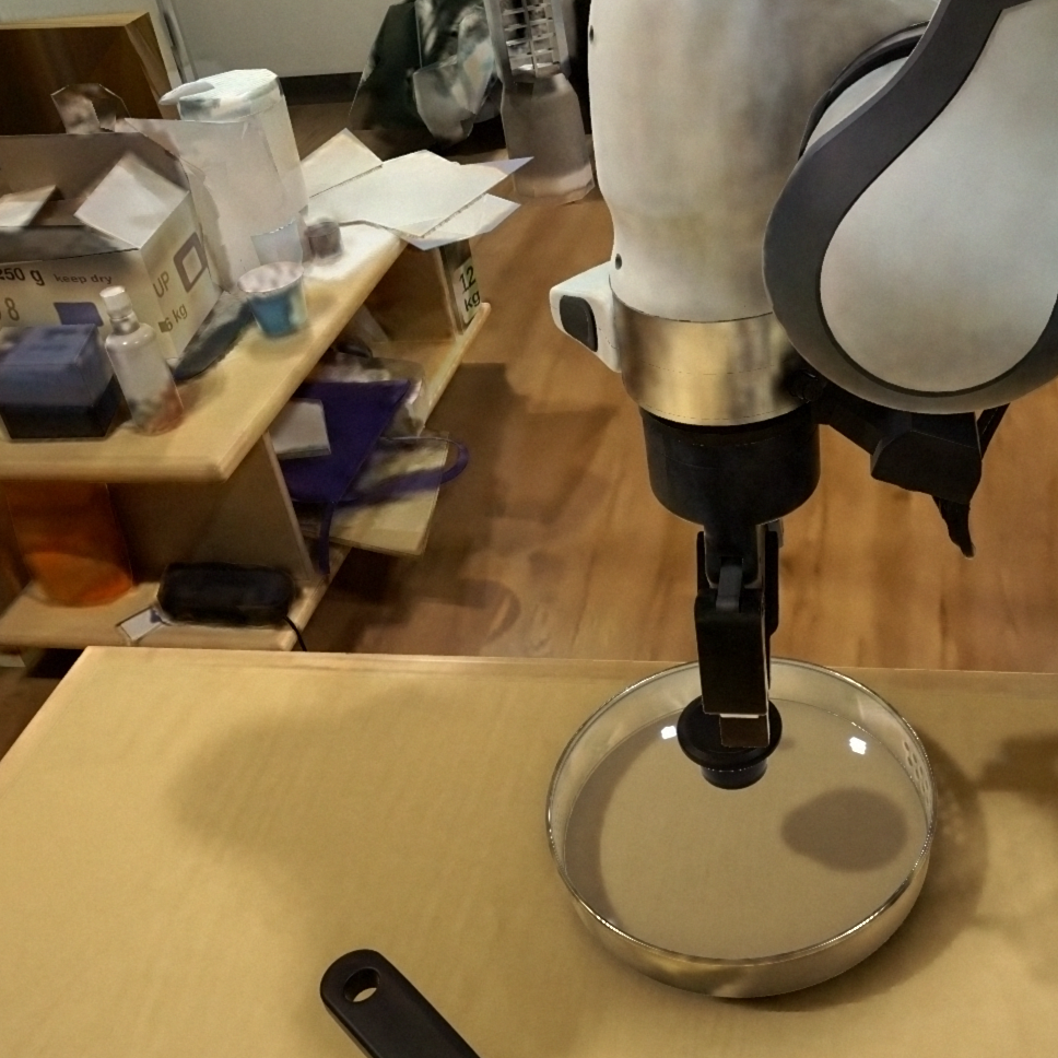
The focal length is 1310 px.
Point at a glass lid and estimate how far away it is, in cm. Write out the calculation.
Position in the image: (636, 795)
Edges: (547, 839), (937, 816)
Size in pixels = √((937 − 547)² + (839 − 816)²) = 391 px
Real size ≈ 20.0 cm
Distance from the camera = focal length × real size / size in pixels = 1310 × 20.0 / 391 = 67.0 cm
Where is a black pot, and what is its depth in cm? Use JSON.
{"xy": [415, 1043], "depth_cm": 52.7}
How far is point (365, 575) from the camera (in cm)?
221.9
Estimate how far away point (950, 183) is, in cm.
35.2
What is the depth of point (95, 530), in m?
1.999
